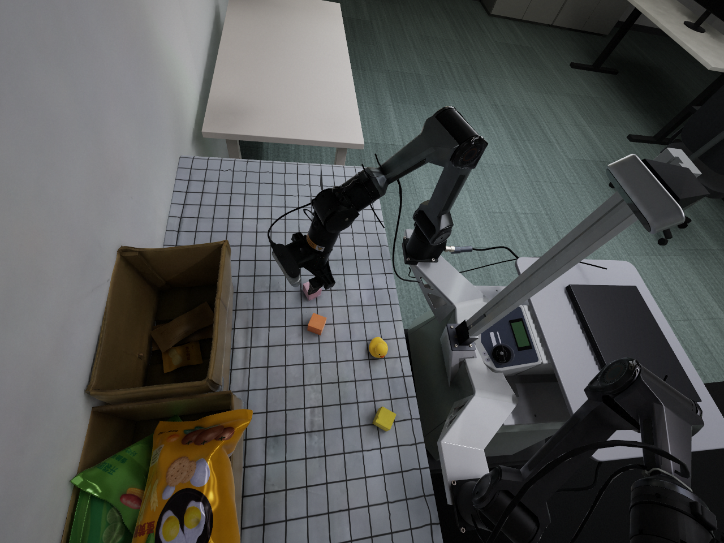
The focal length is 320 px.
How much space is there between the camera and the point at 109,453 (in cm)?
54.2

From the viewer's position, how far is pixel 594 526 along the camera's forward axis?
54.00 inches

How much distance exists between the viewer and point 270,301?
80.9cm

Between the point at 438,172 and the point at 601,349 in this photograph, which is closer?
the point at 601,349

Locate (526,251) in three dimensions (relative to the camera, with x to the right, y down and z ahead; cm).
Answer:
(108.8, -12.9, 212.6)

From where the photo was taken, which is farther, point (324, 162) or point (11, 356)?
point (324, 162)

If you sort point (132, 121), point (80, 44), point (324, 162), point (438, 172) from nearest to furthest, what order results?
point (80, 44)
point (132, 121)
point (324, 162)
point (438, 172)

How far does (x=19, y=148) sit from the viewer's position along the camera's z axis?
1.274 feet

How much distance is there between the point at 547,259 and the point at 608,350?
477 mm

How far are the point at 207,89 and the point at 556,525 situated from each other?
2.413 metres

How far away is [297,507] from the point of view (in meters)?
0.607

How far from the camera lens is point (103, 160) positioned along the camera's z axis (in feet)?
1.875

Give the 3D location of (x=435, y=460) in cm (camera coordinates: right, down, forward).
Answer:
(27.1, 69.1, 117.7)

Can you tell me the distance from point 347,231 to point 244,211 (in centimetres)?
30.3

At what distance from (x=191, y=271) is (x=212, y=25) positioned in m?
1.558

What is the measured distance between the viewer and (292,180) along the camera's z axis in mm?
1030

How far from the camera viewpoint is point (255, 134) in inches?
45.18
